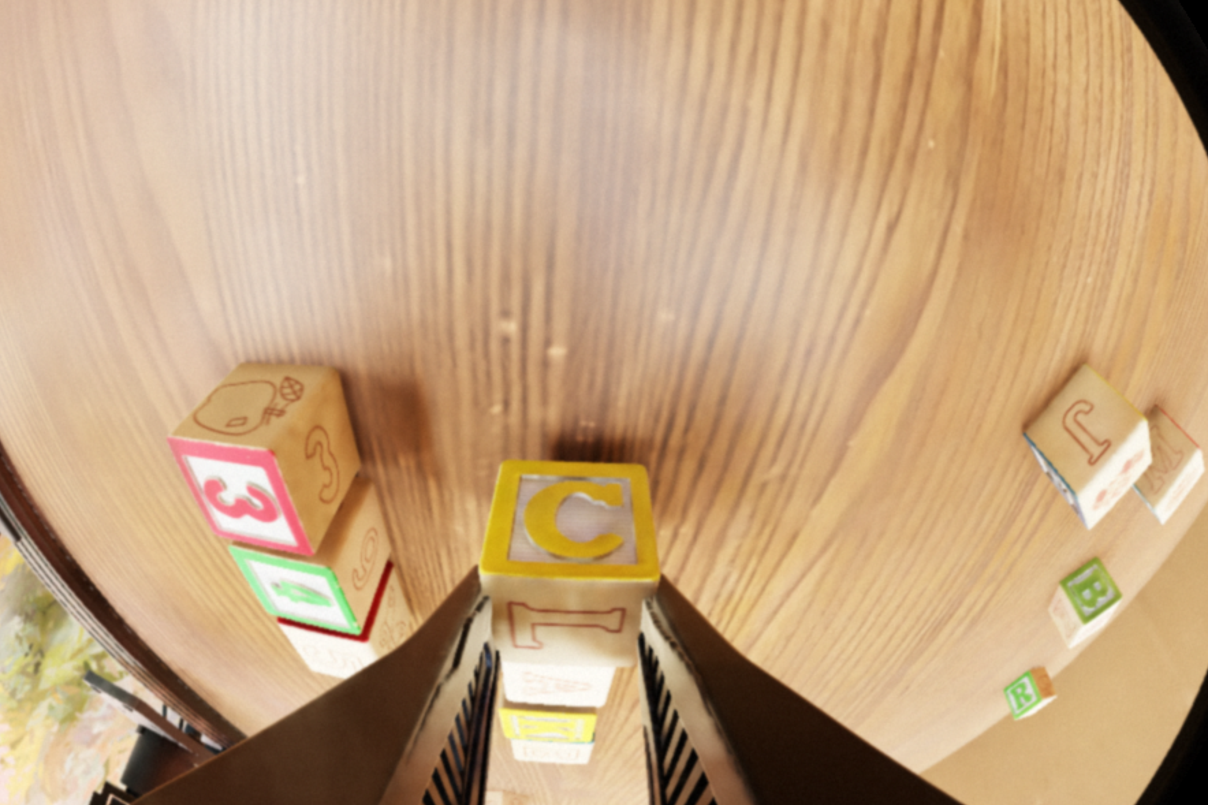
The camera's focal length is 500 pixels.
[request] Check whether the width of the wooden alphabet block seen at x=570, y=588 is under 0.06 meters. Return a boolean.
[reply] True
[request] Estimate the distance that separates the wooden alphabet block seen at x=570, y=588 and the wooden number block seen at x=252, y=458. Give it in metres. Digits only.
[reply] 0.061
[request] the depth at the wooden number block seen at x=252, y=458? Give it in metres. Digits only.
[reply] 0.078
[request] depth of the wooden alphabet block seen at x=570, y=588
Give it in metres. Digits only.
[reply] 0.076
